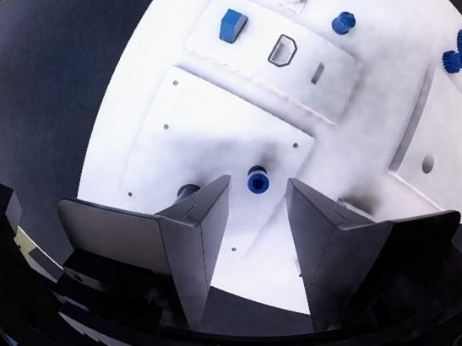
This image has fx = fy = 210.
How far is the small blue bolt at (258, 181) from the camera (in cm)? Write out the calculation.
Physical size ~ 1.3 cm
Edge pixels: (250, 190), (266, 174)
Size in the image = sqrt((266 - 250)**2 + (190 - 174)**2) = 23 px
Distance = focal length * physical size / size in the image = 210 * 1.3 / 23 = 11.9 cm
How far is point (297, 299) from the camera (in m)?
0.167
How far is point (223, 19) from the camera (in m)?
0.112
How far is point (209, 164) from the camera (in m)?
0.140
